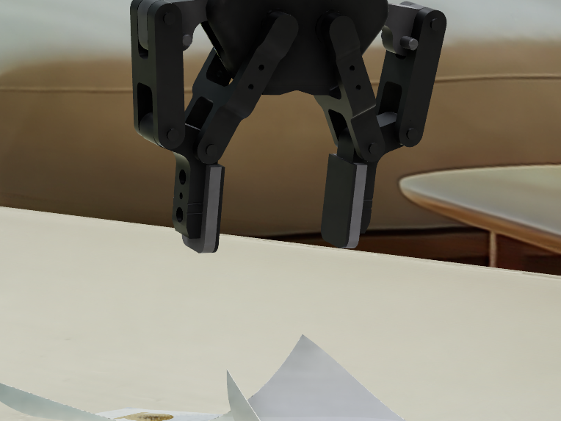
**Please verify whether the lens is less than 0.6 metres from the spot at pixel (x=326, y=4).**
no

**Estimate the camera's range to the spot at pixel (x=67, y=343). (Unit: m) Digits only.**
1.3

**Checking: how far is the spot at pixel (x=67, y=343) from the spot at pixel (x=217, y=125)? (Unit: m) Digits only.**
0.5

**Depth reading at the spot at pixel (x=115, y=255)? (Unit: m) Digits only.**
1.5

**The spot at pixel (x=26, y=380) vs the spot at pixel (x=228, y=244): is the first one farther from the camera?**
no

